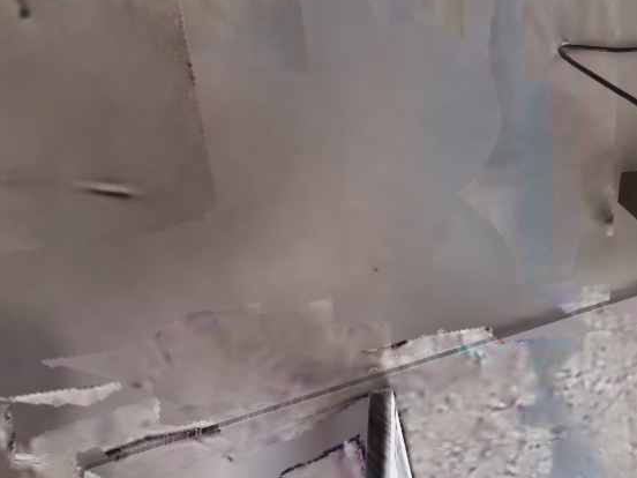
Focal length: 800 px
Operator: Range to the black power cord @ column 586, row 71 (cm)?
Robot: 85.2 cm.
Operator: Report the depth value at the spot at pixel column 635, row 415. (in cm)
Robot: 125.8 cm.
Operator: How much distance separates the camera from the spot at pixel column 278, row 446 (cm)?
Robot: 123.0 cm.
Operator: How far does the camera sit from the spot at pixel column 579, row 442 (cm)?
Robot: 127.3 cm.
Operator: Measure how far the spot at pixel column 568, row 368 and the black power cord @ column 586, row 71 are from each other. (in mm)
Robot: 530 mm.
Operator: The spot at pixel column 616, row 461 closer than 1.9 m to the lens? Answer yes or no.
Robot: Yes.
